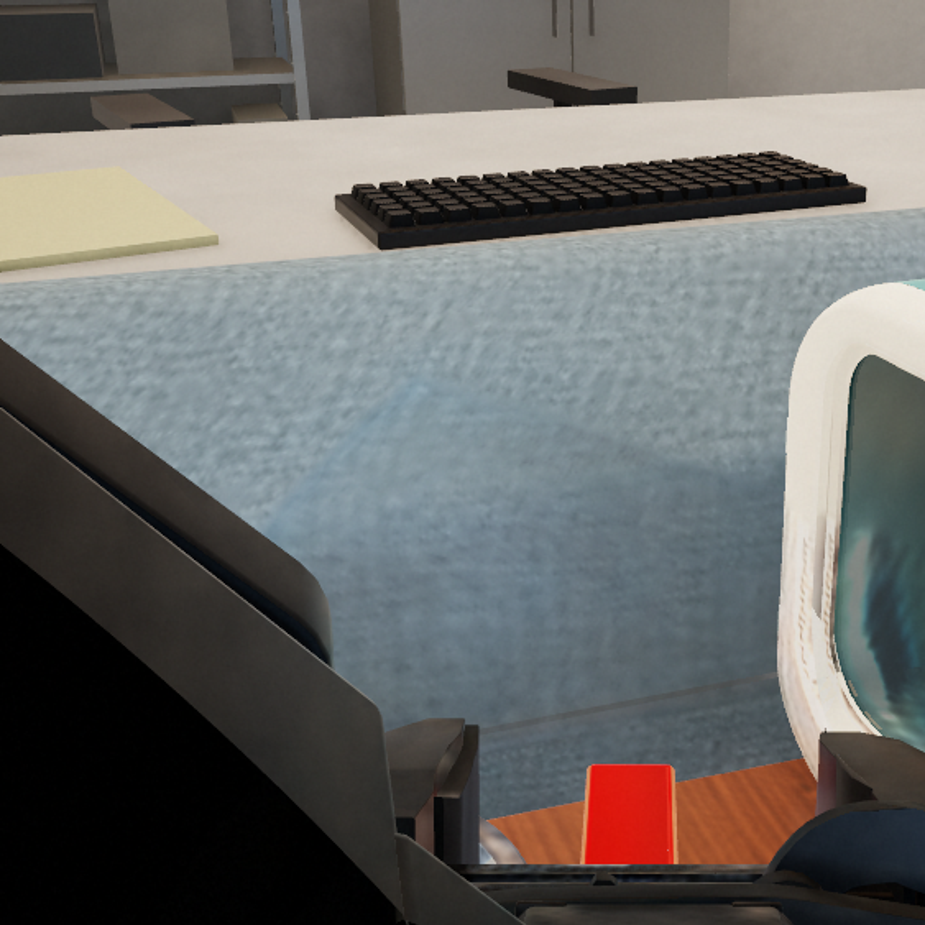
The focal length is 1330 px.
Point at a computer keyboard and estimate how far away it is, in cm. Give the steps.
Location: (524, 207)
Edge pixels: (345, 219), (846, 176)
Apparent size = sqrt((846 - 345)^2 + (219 - 176)^2) = 503 px
Real size: about 35.7 cm
Distance = focal length * real size / apparent size = 1330 * 35.7 / 503 = 94.4 cm
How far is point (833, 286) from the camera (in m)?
0.503
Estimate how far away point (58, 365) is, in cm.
41.9
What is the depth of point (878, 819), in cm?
14.4
